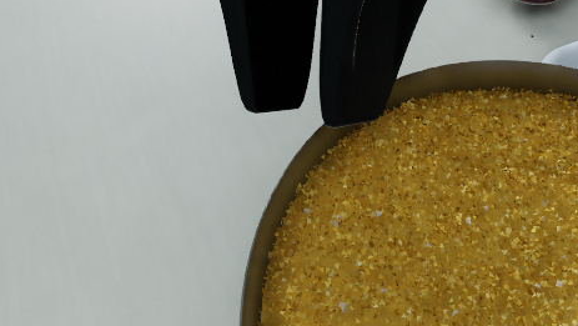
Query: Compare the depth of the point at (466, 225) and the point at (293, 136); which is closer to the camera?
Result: the point at (466, 225)
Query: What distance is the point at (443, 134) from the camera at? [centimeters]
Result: 13.8 centimetres
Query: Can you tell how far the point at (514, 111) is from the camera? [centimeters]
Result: 14.1 centimetres
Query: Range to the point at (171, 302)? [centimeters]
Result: 18.6 centimetres
